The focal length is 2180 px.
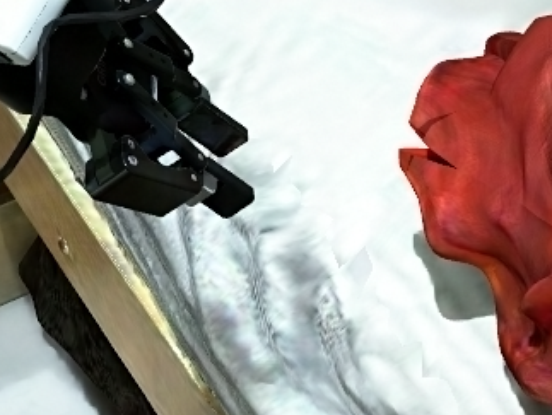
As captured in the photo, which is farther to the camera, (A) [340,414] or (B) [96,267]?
(B) [96,267]

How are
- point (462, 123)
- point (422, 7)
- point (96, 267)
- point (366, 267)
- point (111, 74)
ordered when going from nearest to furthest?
point (111, 74) < point (462, 123) < point (366, 267) < point (422, 7) < point (96, 267)

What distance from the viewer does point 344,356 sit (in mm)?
1312

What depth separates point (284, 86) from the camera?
4.658ft

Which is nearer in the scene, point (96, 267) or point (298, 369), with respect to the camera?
point (298, 369)

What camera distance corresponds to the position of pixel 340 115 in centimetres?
140.2

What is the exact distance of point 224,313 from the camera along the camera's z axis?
1.393m

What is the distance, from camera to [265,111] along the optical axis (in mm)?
1413

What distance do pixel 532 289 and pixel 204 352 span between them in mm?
356

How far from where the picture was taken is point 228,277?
4.575ft

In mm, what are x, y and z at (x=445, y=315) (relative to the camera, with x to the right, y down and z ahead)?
(101, 65, 1302)

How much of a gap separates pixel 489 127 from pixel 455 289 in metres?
0.117

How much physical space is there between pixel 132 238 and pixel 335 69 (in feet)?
0.742

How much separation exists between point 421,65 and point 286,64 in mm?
89

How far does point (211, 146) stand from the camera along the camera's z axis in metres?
1.144

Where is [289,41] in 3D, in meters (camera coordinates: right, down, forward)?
(0.009, -0.109, 1.438)

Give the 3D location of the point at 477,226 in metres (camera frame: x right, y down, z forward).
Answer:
(0.114, 0.011, 1.225)

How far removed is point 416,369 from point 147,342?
0.365 m

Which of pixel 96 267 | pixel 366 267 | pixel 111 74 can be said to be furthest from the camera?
pixel 96 267

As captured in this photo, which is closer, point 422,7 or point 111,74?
point 111,74

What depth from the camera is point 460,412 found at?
126.4 centimetres

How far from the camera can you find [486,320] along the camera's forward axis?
1.294 m

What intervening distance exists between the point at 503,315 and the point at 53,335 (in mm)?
822
